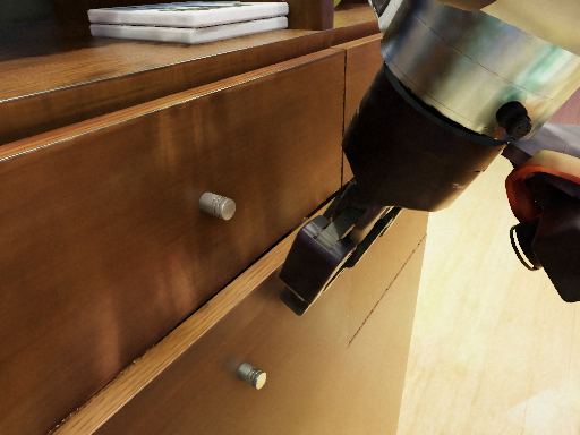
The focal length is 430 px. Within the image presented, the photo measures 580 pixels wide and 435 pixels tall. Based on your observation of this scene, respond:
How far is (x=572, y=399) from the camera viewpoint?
130.1 centimetres

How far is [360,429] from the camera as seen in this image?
2.321 ft

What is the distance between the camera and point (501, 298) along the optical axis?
5.611ft

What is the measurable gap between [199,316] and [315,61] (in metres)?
0.190

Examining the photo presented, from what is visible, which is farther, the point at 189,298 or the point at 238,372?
the point at 238,372

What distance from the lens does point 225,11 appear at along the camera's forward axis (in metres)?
0.287

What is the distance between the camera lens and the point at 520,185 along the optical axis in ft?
0.669

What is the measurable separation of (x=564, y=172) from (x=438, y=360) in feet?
4.647

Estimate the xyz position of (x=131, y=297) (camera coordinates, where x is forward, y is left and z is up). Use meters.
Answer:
(0.211, 0.077, -0.039)

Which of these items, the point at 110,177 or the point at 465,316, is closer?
the point at 110,177

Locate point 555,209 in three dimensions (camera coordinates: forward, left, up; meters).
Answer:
(0.187, -0.115, 0.004)

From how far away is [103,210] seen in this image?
0.186 metres

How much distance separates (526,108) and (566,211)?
0.149 feet

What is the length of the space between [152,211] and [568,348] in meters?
1.684

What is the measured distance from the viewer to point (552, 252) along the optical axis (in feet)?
0.548

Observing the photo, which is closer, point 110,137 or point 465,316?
point 110,137

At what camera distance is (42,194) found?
0.161 m
